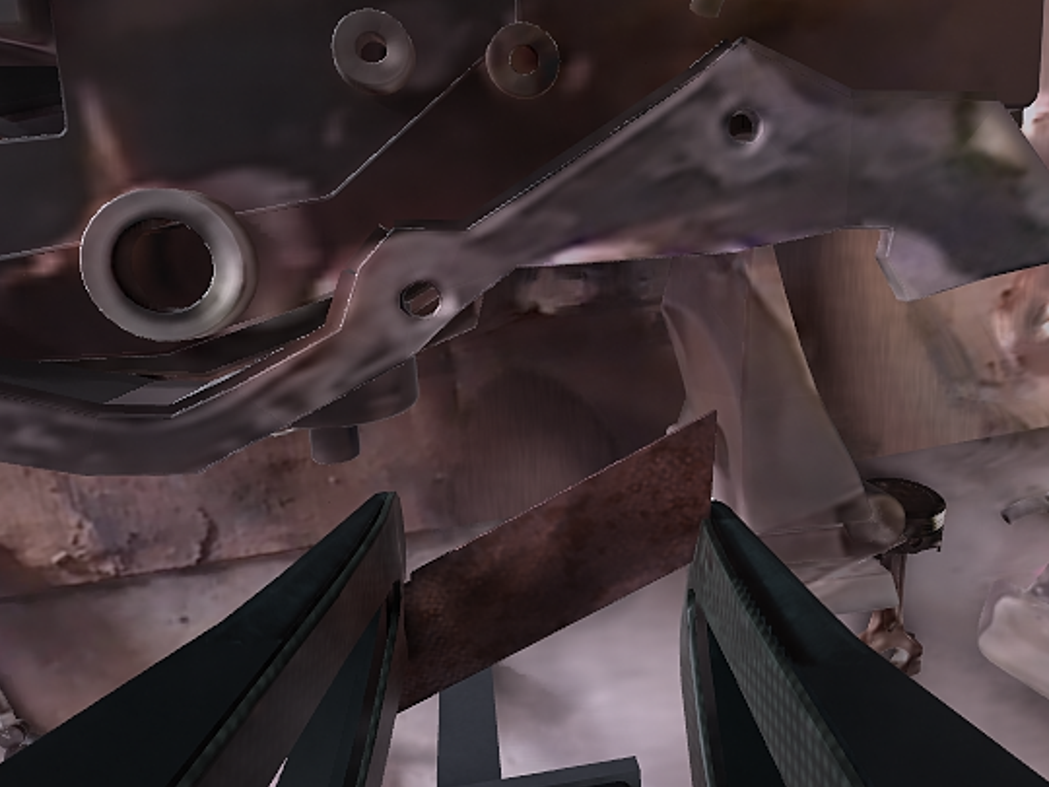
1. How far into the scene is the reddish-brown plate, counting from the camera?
~0.096 m.
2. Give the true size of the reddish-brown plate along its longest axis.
~0.048 m.
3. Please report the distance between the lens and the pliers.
~0.520 m.
